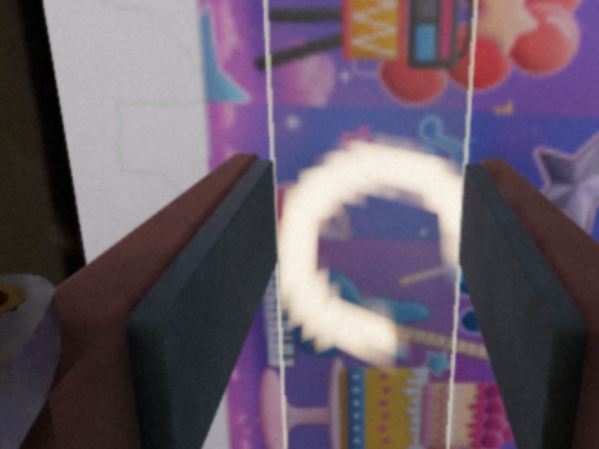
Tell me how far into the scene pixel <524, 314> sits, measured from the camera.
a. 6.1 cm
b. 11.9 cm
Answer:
a.
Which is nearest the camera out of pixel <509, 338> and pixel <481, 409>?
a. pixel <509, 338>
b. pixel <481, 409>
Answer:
a.
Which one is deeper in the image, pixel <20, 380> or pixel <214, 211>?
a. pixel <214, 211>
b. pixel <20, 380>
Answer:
a.
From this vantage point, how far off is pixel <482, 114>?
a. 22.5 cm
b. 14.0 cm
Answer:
b.
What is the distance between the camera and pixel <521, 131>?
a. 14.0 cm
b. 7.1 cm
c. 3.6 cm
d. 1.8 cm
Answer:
a.
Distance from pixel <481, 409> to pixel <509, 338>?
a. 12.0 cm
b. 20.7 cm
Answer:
a.
